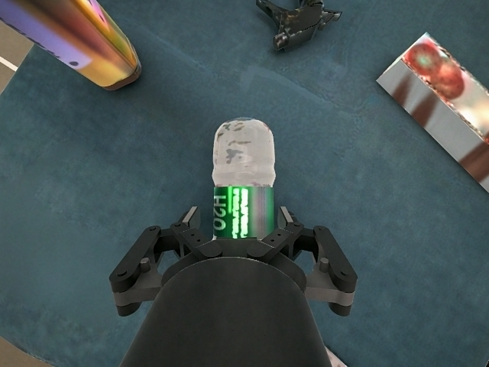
Q: Tell me the sideways distance I'd have to cover to line up with pixel 452,160. [millimeters] Format: JSON Use signs: + is left.
A: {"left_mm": -270}
Q: Does the end effector need a leftward or rightward shift to align with pixel 132,66? Format: JSON
A: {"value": "left"}
Q: You're looking through the wrist camera. How would you move to aim straight at pixel 464,216 (millimeters)? Format: JSON Use signs: + is left and up.
A: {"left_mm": -279, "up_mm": -14}
Q: How far does the TCP still need to travel forward to reach the level of pixel 452,160 (millimeters)? Format: JSON
A: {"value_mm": 41}
Q: How far is it, along the gripper's heading, from the fingertips to pixel 464,216 (millimeters)? Format: JSON
A: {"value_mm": 17}
Q: Operator here: in the gripper camera, should I jog up or down to aim at pixel 452,160? Format: JSON
A: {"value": "up"}
Q: In the direction the gripper is pointing, how far off is pixel 132,66 (millimeters)? Format: JSON
A: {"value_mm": 64}
